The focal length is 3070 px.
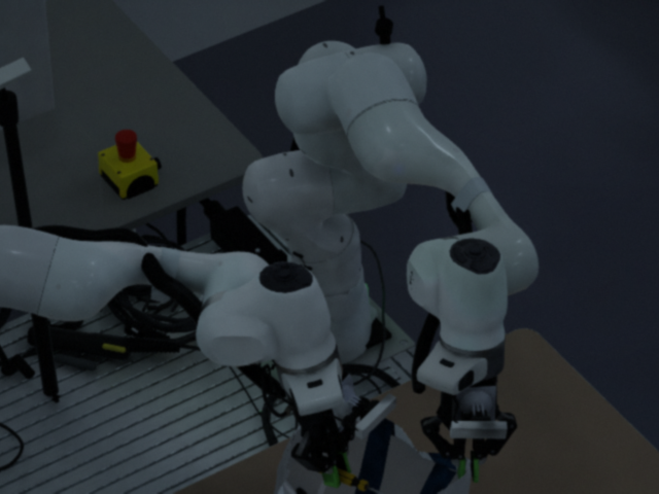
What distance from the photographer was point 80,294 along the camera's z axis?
4089 mm

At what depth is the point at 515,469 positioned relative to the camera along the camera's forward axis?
4587mm

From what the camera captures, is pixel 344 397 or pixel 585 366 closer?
pixel 344 397

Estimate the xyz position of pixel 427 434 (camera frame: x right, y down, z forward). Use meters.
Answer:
(0.135, 0.257, 4.199)

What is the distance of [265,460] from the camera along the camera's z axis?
460.6cm

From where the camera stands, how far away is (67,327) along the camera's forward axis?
4979 millimetres

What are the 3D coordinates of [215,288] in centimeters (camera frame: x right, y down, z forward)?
(-15.4, 5.6, 415.3)

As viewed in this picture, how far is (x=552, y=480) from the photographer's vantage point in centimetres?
457.1

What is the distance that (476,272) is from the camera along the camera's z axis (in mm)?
4063

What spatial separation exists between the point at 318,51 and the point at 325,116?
0.158 meters

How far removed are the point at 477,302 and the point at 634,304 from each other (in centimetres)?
212.0

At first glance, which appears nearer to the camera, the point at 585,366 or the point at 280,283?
the point at 280,283

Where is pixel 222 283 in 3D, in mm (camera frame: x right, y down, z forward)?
(-144, 49, 4153)

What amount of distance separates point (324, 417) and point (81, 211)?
3.426 ft

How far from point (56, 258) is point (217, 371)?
888 mm

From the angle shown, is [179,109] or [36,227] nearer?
[36,227]

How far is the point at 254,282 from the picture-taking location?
13.421 feet

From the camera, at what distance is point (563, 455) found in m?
4.608

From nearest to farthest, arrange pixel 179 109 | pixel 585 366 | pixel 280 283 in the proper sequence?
pixel 280 283
pixel 179 109
pixel 585 366

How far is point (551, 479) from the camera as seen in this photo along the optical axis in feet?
15.002

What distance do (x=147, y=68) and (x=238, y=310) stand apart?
1.353 m

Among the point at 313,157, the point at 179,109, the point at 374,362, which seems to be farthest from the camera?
the point at 179,109

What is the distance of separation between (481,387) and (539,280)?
2091 mm
